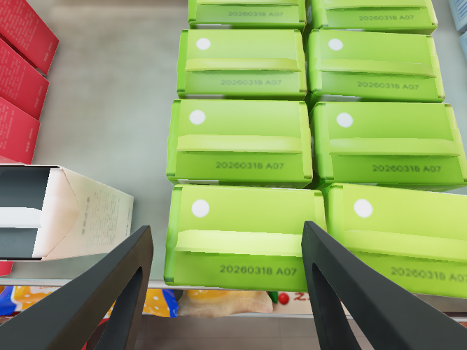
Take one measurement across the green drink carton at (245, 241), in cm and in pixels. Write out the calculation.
Actual span ≈ 3.9 cm
Opposite edges: (243, 289), (248, 186)
Apparent span = sqrt((248 - 243)^2 + (289 - 186)^2) = 103 px
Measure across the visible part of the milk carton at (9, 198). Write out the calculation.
Actual span ≈ 4.0 cm
Opposite edges: (9, 261), (10, 164)
Apparent span = sqrt((10 - 9)^2 + (261 - 164)^2) = 97 px
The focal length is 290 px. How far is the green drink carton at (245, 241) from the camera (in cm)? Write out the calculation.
Depth = focal length * actual span / apparent span = 290 * 3.9 / 103 = 11.0 cm
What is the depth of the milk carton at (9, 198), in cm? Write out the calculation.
Depth = focal length * actual span / apparent span = 290 * 4.0 / 97 = 12.0 cm
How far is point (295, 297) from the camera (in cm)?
34.2
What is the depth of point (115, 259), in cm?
8.4
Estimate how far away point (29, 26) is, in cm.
23.6
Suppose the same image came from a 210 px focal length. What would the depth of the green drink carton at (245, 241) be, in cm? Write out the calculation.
Depth = focal length * actual span / apparent span = 210 * 3.9 / 103 = 8.0 cm
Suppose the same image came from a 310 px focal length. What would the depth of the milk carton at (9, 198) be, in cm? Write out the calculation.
Depth = focal length * actual span / apparent span = 310 * 4.0 / 97 = 12.8 cm
